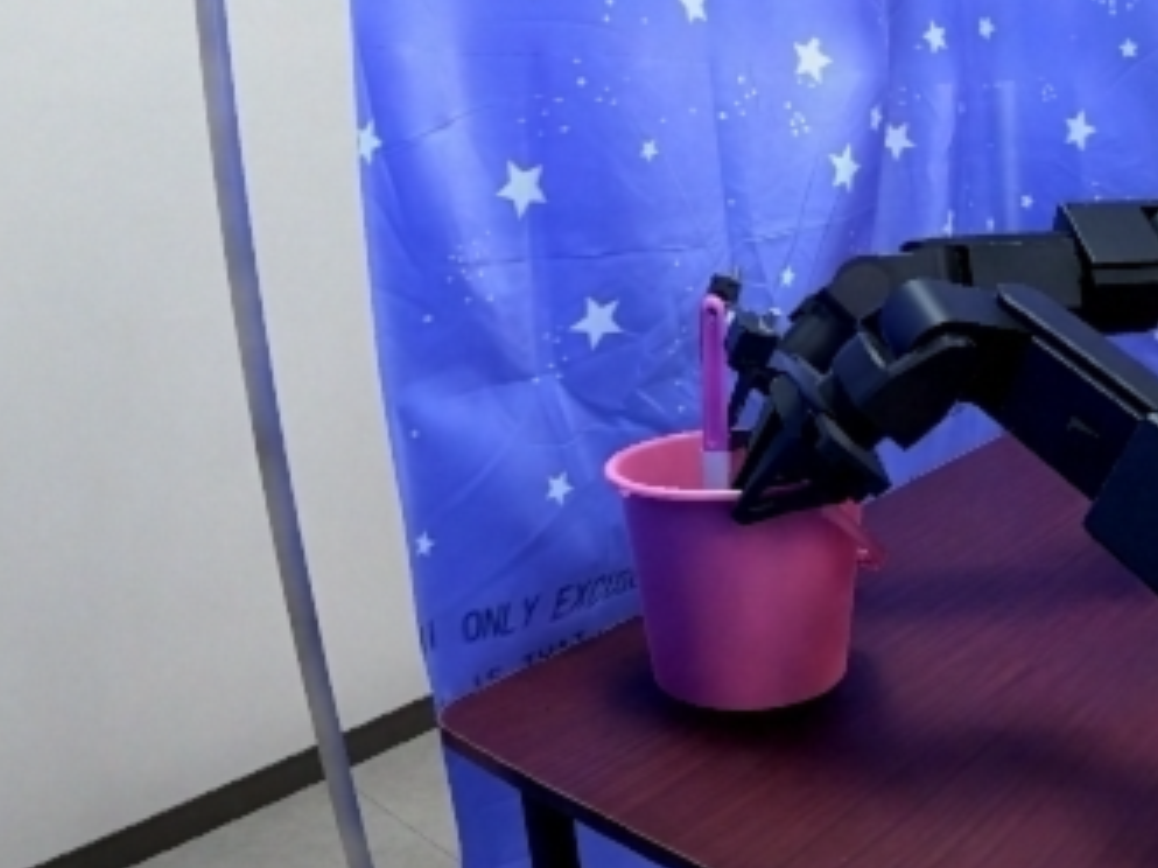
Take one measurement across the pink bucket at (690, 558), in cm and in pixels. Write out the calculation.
Actual size ≈ 17.7 cm
Edges: (640, 591), (870, 535)
Size in the image = √((870 - 640)² + (591 - 535)²) = 237 px
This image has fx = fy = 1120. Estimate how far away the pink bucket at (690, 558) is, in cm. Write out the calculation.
Distance = focal length · actual size / size in the image = 1120 · 17.7 / 237 = 83.6 cm
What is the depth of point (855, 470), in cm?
71.2
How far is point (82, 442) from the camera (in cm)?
175.5
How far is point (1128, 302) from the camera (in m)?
0.881
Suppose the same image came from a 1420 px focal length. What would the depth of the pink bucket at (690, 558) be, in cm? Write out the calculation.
Distance = focal length · actual size / size in the image = 1420 · 17.7 / 237 = 106.1 cm
